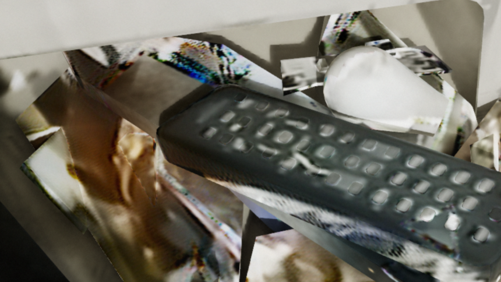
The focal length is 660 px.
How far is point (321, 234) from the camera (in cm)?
28.4
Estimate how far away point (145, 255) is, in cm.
32.5
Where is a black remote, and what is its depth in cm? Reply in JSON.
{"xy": [218, 142], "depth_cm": 30.0}
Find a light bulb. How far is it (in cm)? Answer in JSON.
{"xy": [385, 88], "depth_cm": 30.6}
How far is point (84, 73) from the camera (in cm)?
37.8
